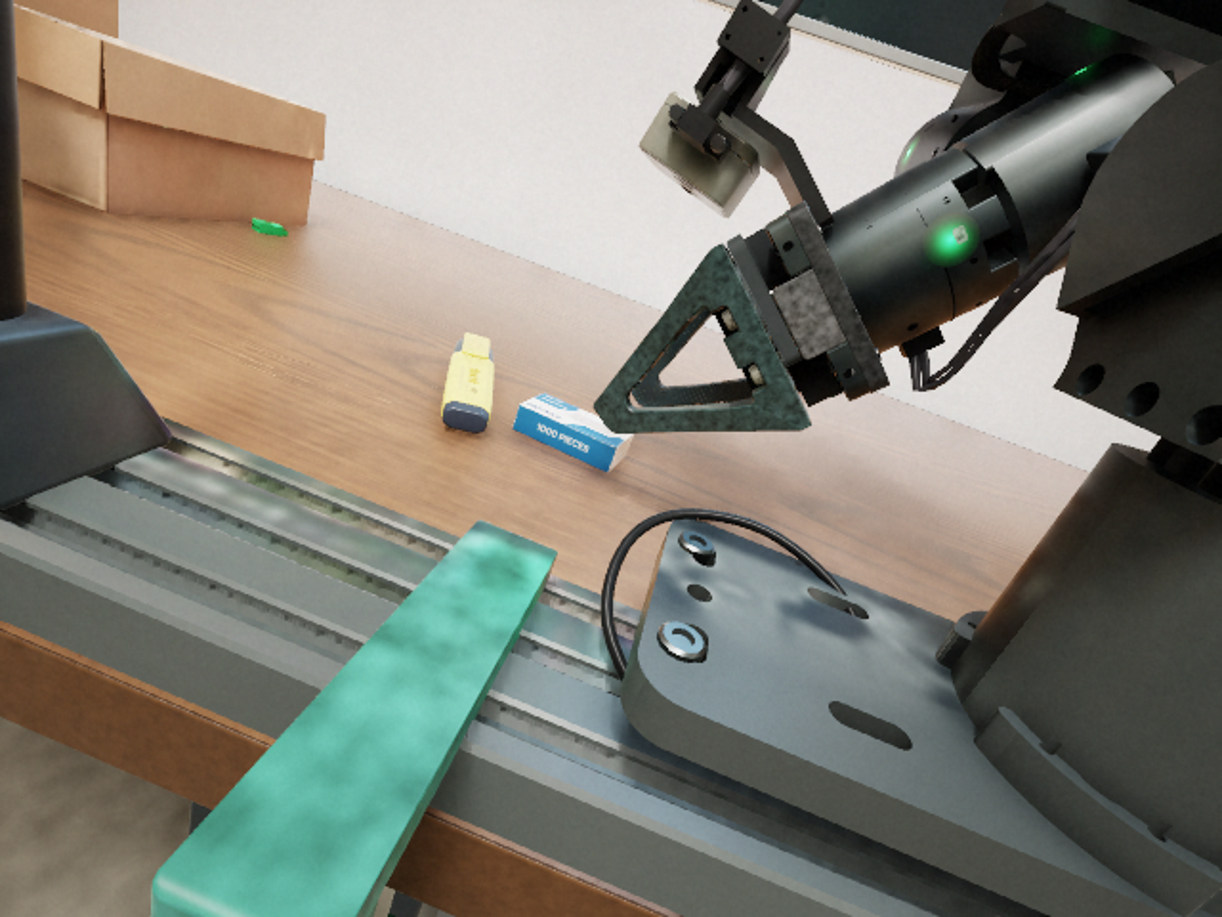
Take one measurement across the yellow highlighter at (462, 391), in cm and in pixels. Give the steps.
True size: about 2.2 cm
Edge pixels: (445, 388), (492, 397)
Apparent size = sqrt((492 - 445)^2 + (397 - 388)^2) = 48 px
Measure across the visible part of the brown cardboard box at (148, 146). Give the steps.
True size: about 11.0 cm
Edge pixels: (126, 213), (178, 59)
Apparent size = sqrt((178 - 126)^2 + (213 - 59)^2) = 163 px
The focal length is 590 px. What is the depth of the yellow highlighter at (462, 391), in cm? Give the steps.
Depth = focal length * true size / apparent size = 590 * 2.2 / 48 = 27.0 cm
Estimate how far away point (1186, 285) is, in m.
0.094
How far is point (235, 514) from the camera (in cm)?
14.1
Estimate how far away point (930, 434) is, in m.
0.678
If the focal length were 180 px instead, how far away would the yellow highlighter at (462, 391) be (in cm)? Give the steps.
Depth = focal length * true size / apparent size = 180 * 2.2 / 48 = 8.3 cm
